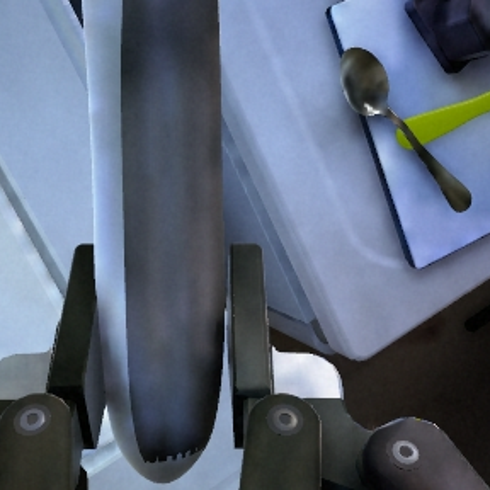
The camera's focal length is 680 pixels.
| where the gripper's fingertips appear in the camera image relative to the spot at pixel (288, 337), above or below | Above |
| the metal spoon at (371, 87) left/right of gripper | Right |
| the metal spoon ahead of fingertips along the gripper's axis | 11.8 in |
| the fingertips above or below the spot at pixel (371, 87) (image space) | Below |
